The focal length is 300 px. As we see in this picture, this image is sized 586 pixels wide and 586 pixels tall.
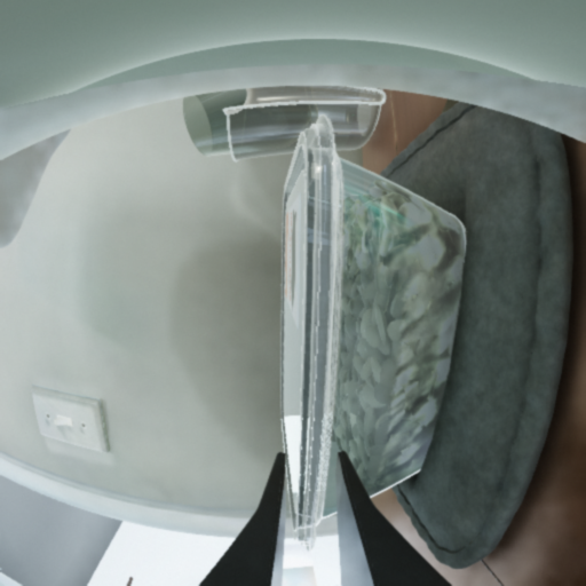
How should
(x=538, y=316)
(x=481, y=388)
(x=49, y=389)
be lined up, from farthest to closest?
1. (x=49, y=389)
2. (x=481, y=388)
3. (x=538, y=316)

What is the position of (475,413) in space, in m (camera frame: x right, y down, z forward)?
(0.066, 0.044, 0.088)

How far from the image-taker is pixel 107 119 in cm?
27.9

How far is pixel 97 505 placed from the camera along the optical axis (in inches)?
10.26

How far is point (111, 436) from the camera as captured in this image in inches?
11.08

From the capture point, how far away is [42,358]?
27.3 cm

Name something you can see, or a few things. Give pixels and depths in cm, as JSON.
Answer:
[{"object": "gray mat", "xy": [498, 406], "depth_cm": 7.7}, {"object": "clear plastic package", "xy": [374, 333], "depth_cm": 9.8}]

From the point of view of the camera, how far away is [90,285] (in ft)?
0.92

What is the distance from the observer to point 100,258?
11.06 inches

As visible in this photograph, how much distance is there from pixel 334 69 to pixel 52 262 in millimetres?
392

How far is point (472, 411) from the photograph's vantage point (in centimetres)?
9.0

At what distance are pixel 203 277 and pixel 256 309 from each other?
0.06 meters

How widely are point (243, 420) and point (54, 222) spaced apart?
1.072 ft

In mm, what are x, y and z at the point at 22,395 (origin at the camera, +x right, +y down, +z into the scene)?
(-369, 140, 268)

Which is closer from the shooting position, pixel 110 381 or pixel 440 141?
pixel 440 141

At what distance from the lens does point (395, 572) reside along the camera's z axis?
46mm

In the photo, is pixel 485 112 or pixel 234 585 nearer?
pixel 234 585

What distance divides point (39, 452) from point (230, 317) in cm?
36.1
